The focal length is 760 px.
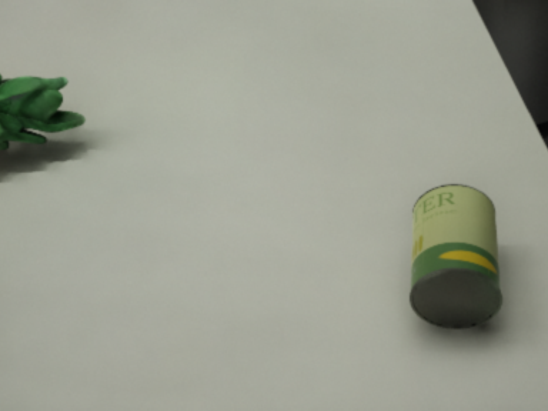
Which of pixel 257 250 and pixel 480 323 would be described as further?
pixel 257 250

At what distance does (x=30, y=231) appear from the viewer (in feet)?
1.605

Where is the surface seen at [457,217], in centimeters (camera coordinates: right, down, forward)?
(9.1, 0.6, 37.5)

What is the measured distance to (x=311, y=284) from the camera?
418 millimetres

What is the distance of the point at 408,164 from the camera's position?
1.569ft

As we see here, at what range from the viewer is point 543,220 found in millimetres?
424

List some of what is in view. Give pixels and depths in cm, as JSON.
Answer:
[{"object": "small green can", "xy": [458, 230], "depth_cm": 36.9}]

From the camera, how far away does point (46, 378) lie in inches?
15.74

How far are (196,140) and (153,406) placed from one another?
21.2cm

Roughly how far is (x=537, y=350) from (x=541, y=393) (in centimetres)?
2.4

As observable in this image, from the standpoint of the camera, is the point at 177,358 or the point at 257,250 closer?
the point at 177,358

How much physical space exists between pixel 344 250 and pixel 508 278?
91 mm

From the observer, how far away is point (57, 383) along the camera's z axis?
0.397m

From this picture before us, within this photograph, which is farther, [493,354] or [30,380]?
[30,380]

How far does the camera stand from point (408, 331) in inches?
15.10

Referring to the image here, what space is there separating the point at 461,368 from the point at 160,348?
15.4 centimetres

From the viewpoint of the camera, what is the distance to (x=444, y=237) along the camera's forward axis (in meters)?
0.367

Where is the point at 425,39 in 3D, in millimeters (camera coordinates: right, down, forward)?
(117, -128, 583)
